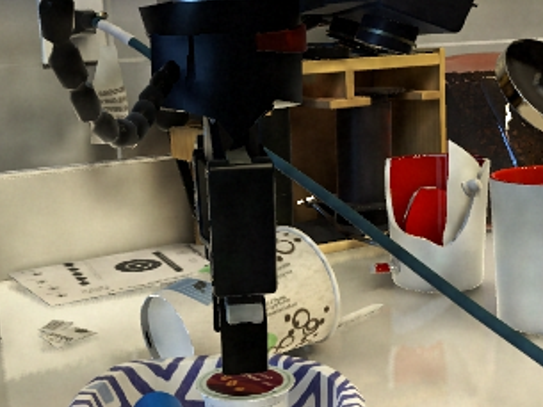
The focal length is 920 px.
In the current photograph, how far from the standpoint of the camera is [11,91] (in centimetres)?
88.4

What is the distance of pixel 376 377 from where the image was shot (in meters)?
0.585

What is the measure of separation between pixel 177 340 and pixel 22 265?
13.90 inches

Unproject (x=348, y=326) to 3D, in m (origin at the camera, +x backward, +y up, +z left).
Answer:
(-0.694, -0.093, -0.058)

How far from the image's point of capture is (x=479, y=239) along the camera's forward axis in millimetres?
774

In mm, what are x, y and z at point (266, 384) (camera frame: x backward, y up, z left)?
(-453, -90, 3)

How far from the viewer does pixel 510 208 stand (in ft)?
2.119

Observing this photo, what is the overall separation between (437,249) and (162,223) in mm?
321

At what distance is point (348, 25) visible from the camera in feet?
1.514

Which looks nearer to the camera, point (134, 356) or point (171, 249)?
point (134, 356)

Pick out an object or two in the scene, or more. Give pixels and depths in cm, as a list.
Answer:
- printed paper (73, 278): 85.5 cm
- teal cable (405, 258): 59.3 cm

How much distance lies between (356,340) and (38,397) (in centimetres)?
22.8

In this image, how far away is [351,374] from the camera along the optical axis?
1.946ft

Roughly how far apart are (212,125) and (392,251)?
0.230 m

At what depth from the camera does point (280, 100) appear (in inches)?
16.25

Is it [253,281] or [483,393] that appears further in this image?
[483,393]

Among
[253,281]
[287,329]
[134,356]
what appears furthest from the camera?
[134,356]

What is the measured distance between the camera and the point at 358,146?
3.240 ft
